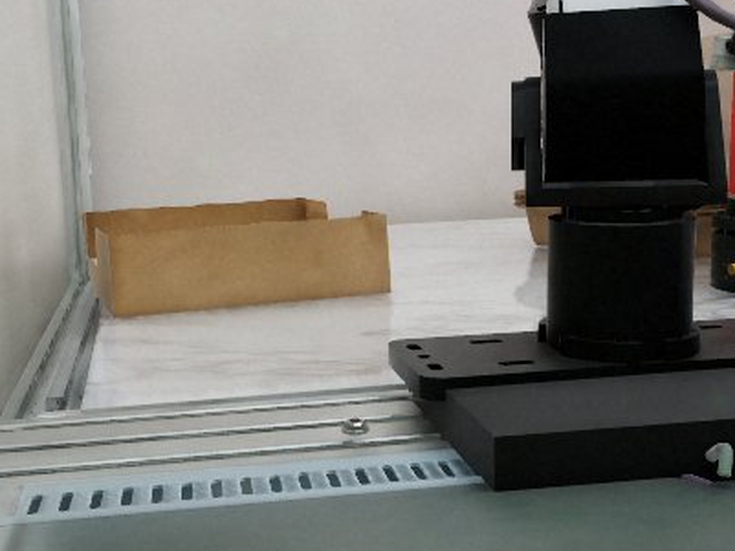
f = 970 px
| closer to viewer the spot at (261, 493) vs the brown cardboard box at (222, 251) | the spot at (261, 493) |
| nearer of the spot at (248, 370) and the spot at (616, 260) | the spot at (616, 260) |
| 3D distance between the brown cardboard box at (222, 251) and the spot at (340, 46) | 58 cm |
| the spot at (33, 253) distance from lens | 83 cm |
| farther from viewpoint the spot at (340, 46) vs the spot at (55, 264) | the spot at (340, 46) |
